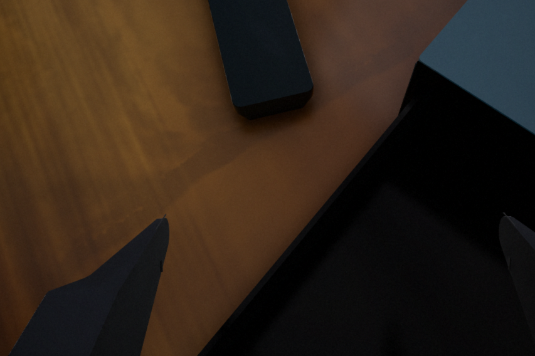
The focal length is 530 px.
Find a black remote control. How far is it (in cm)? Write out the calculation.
Pixel: (266, 36)
Opposite edges: (217, 39), (293, 21)
Size in pixels = √((293 - 217)² + (39 - 21)²) = 78 px
Physical size ≈ 3.7 cm
Depth = focal length × physical size / size in pixels = 530 × 3.7 / 78 = 25.1 cm
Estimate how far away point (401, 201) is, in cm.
22.4
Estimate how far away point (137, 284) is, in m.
0.102
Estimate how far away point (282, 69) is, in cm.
23.7
